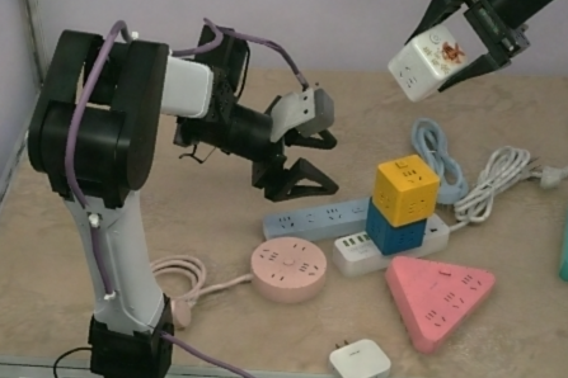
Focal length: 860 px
How much jaw opening does the yellow cube socket adapter located at 395,197 require?
roughly 9.2cm
For a two-finger grasp, how wide is the pink round power strip located at 282,263?
roughly 9.9cm
Is the white cube socket adapter located at 445,56 nearer to the camera than the pink round power strip located at 282,263, or the other way round?
the white cube socket adapter
Distance, the yellow cube socket adapter located at 395,197 to the pink triangular power strip located at 431,302?
roughly 13.9cm
